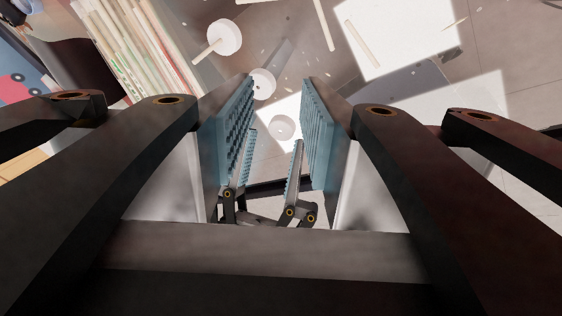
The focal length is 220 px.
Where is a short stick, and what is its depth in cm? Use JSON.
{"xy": [370, 56], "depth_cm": 17.2}
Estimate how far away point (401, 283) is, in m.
0.018
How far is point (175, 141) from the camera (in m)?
0.035
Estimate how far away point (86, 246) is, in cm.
1.7
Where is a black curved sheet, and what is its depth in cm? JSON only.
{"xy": [81, 58], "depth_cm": 24.5}
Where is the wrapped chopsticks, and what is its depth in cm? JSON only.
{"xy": [130, 49], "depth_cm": 22.7}
